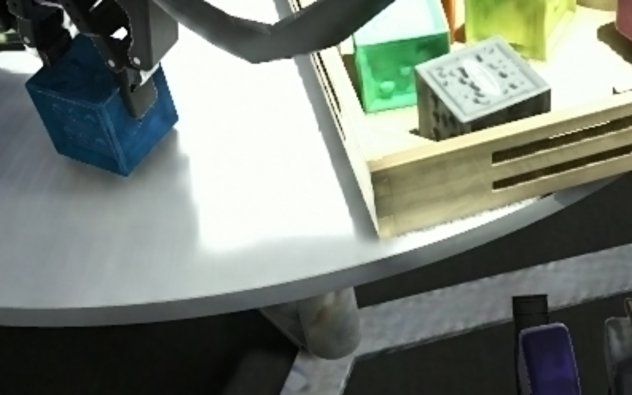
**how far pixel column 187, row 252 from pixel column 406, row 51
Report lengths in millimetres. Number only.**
167

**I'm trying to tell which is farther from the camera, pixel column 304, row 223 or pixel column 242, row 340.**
pixel column 242, row 340

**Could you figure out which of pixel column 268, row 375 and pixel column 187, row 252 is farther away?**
pixel column 268, row 375

